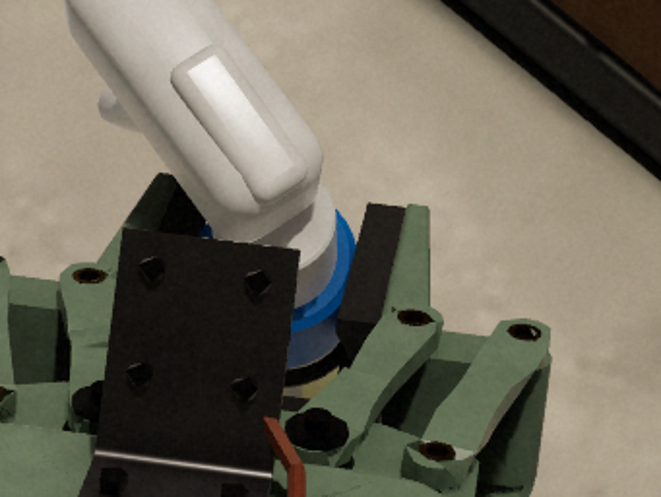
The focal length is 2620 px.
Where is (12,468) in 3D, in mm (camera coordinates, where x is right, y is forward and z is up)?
(-48, 397, -33)

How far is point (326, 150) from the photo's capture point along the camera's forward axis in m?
0.726

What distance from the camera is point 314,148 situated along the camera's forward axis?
1.533 ft

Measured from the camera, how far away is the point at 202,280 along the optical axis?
15.49 inches

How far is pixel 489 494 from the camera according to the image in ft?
1.535

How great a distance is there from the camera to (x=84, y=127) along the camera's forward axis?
0.735 metres

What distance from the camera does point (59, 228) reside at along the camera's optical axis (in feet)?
2.371

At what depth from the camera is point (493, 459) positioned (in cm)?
46.3

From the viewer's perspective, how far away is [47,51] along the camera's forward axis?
746 mm

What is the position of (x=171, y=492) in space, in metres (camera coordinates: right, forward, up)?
(-0.023, 0.388, -0.036)

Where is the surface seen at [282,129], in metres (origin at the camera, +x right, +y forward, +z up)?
(-0.009, 0.465, 0.021)

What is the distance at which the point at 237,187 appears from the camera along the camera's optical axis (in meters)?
0.462
